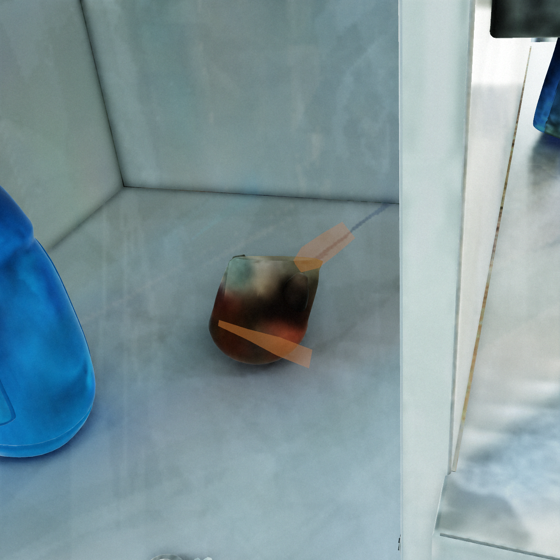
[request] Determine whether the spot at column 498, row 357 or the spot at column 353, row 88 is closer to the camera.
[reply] spot at column 498, row 357
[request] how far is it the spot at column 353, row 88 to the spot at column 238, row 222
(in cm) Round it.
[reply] 10
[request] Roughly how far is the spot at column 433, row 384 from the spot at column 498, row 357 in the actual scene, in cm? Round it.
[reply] 4
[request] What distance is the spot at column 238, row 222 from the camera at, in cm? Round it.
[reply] 40
